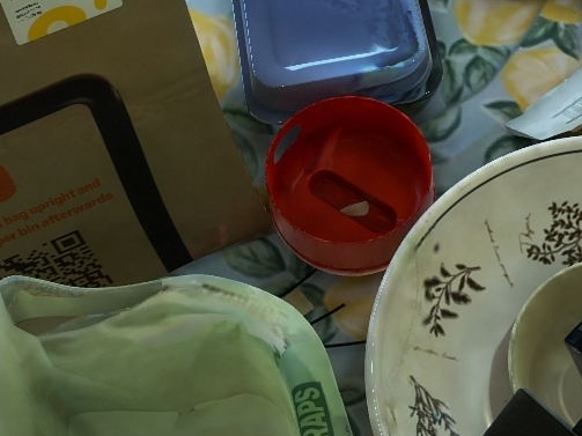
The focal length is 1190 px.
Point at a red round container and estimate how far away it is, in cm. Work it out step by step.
Location: (341, 133)
Opposite edges: (294, 253), (397, 109)
Span in pixels = sqrt((397 - 294)**2 + (253 - 109)**2) = 177 px
Physical span ~ 12.8 cm
Distance from the camera = focal length * physical span / span in pixels = 1190 * 12.8 / 177 = 86.1 cm
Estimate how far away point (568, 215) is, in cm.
85.2
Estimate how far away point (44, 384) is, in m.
0.643
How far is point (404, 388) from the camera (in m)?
0.787
